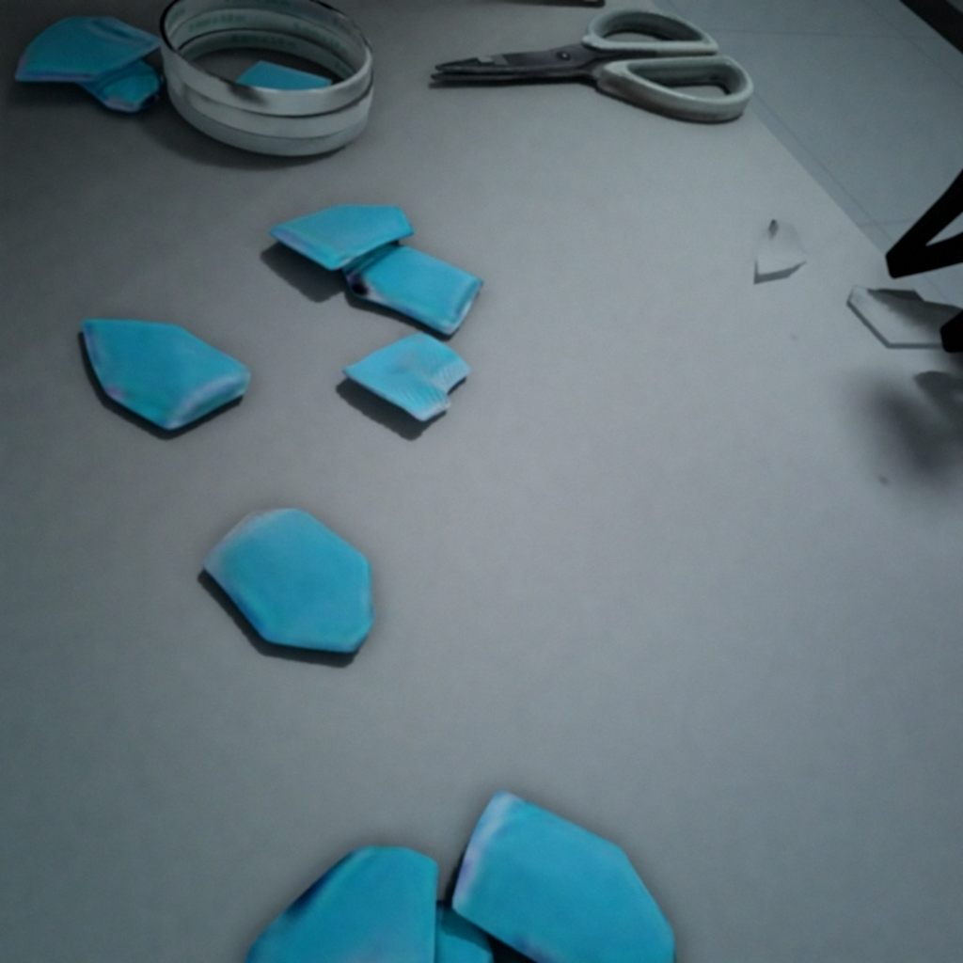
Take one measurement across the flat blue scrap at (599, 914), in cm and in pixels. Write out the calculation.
True size: about 5.3 cm
Edges: (466, 848), (676, 953)
Size in pixels = sqrt((676 - 466)^2 + (953 - 848)^2) = 235 px
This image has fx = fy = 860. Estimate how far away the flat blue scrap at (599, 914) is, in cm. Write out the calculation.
Depth = focal length * true size / size in pixels = 860 * 5.3 / 235 = 19.4 cm
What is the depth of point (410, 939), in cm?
17.7
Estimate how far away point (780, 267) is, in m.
0.371
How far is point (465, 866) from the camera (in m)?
0.187
